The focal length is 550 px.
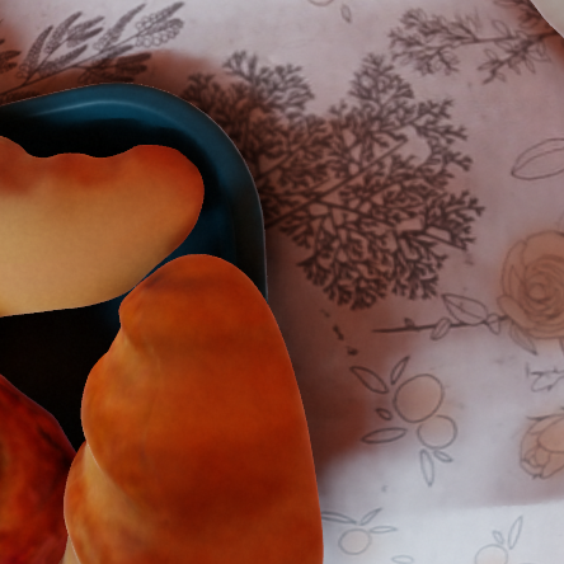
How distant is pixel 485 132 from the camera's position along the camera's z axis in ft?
0.406

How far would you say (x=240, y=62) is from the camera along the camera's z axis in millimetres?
129

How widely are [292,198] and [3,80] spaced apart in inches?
3.53

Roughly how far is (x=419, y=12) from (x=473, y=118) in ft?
0.097

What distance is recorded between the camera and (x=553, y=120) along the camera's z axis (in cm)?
12.1

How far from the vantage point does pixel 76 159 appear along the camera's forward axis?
0.110 m

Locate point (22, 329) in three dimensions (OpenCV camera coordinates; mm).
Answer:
(-70, 12, 136)

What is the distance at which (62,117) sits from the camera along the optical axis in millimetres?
121

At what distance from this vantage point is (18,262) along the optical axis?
10.2cm

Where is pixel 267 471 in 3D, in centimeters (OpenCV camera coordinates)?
(-0.2, 2.9, 8.0)

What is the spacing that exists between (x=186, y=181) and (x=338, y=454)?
7.5cm

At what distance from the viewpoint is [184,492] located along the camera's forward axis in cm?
7.4

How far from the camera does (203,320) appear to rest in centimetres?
8.4

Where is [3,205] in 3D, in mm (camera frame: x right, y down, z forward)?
(-55, -17, 100)

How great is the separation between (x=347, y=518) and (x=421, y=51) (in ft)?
0.390

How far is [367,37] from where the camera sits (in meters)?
0.125

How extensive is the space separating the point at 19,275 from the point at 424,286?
91 mm
